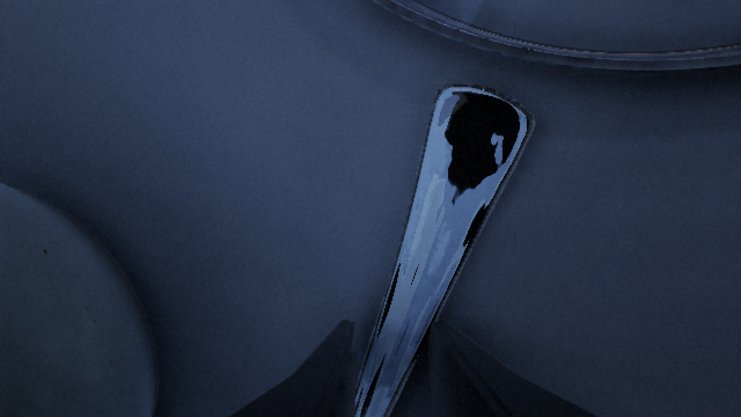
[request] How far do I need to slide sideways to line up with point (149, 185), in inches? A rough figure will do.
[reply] That's 2 in left.
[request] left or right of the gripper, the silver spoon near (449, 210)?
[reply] Going by the photo, right.
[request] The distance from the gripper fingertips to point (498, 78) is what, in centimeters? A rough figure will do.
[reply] About 5 cm straight-line.
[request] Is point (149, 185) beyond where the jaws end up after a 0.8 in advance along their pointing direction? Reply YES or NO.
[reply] YES
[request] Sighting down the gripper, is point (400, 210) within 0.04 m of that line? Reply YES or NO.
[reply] YES
